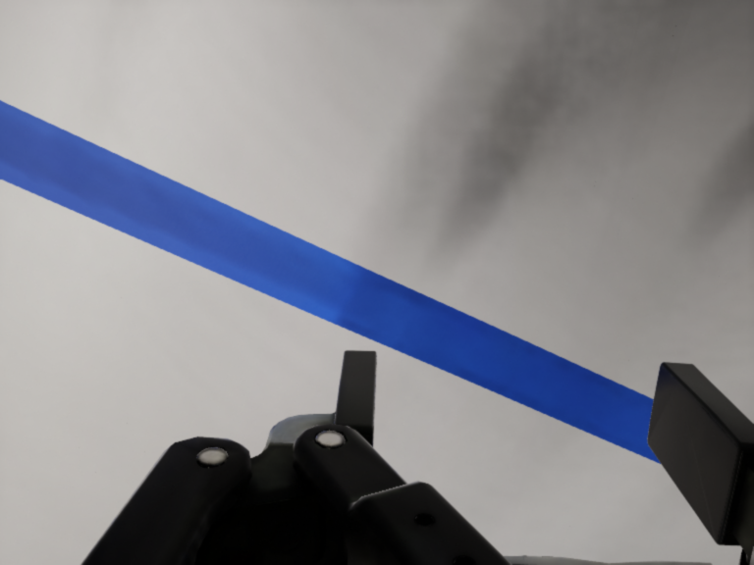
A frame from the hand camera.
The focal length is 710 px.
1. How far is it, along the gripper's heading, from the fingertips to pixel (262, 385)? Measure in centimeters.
around 7.2 centimeters
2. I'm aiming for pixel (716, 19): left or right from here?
right
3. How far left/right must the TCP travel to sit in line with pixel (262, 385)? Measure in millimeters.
left: 73 millimeters
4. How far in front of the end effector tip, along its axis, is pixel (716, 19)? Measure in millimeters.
around 49 millimeters
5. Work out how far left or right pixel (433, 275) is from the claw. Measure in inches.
left: 0.6 inches
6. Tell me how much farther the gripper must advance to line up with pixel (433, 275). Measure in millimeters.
around 64 millimeters
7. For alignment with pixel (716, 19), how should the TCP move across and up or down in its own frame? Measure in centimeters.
right: 5.9 centimeters, up: 8.4 centimeters
